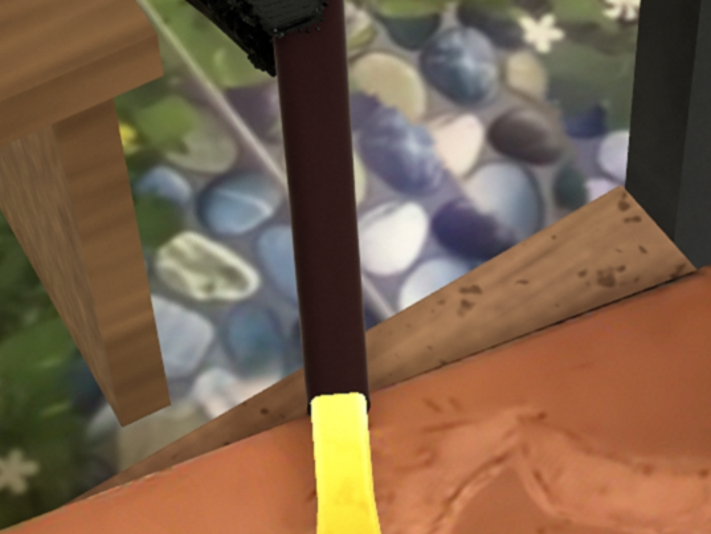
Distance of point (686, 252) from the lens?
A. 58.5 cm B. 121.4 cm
B
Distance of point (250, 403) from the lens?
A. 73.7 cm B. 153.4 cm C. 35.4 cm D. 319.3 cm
A
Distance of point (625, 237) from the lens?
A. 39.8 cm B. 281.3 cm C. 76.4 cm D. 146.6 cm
C
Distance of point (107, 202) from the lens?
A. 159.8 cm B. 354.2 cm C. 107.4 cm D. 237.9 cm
C
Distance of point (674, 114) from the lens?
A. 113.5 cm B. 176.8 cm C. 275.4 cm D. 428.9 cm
A
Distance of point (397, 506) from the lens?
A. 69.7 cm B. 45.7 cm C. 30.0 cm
A
